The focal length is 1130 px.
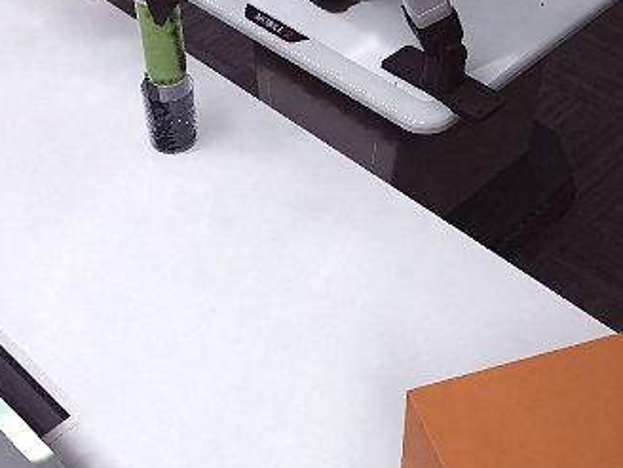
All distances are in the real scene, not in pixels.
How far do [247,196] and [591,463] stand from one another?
679 mm

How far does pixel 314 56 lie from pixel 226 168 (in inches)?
11.60

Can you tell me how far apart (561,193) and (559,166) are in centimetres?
6.2

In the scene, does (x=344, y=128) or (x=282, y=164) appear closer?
(x=282, y=164)

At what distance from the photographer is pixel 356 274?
57.95 inches

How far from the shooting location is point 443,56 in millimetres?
1644

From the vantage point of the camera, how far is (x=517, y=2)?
74.49 inches

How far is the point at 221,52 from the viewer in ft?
10.000

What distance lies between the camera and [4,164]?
1.629m

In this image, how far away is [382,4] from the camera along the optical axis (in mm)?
1892

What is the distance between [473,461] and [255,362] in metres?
0.391

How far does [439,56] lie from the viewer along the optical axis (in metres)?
1.658

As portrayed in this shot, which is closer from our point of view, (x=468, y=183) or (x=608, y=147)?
(x=468, y=183)

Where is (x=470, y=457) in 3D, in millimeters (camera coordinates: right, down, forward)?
(146, 206, 1057)

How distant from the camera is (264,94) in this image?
2197 millimetres

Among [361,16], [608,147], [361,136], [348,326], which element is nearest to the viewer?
[348,326]

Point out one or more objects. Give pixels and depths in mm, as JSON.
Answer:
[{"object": "dark grey glass cup", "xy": [171, 124], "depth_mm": 1596}, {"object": "green metal can", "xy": [171, 40], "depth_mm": 1510}]

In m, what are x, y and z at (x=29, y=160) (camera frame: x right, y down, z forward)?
(-0.414, -0.107, 1.634)
